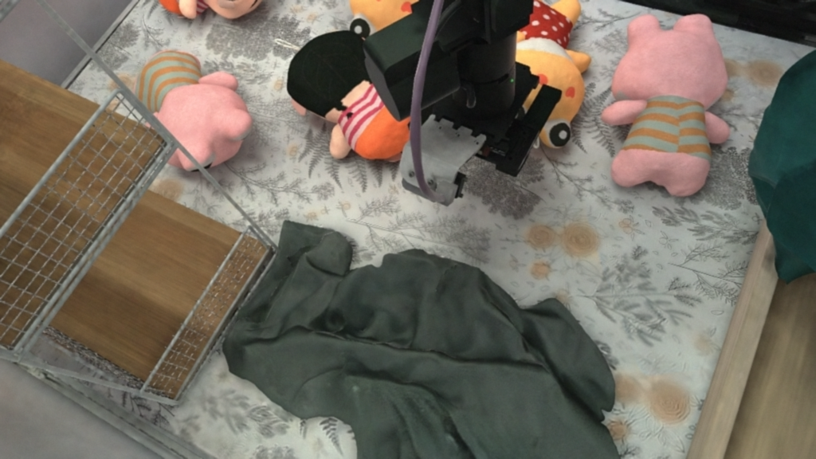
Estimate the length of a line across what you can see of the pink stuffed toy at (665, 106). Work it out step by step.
Actual size ≈ 16.7 cm
Endpoints: (665, 30), (665, 187)
Size in pixels = 187 - 30 = 157 px
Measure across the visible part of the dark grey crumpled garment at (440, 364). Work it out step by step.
Actual size ≈ 39.1 cm
Endpoints: (235, 320), (614, 402)
Size in pixels = sqrt((614 - 235)^2 + (402 - 320)^2) = 388 px
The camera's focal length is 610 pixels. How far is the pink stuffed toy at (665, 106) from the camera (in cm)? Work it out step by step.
Depth = focal length * actual size / size in pixels = 610 * 16.7 / 157 = 64.9 cm
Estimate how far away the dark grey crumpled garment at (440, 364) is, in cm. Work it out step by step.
Depth = focal length * actual size / size in pixels = 610 * 39.1 / 388 = 61.5 cm
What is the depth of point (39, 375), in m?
0.70
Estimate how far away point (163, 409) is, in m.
0.65
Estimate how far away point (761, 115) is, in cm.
69.3
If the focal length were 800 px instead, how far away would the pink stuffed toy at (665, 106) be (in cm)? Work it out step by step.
Depth = focal length * actual size / size in pixels = 800 * 16.7 / 157 = 85.1 cm
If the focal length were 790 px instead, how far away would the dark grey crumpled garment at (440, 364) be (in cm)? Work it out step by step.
Depth = focal length * actual size / size in pixels = 790 * 39.1 / 388 = 79.6 cm
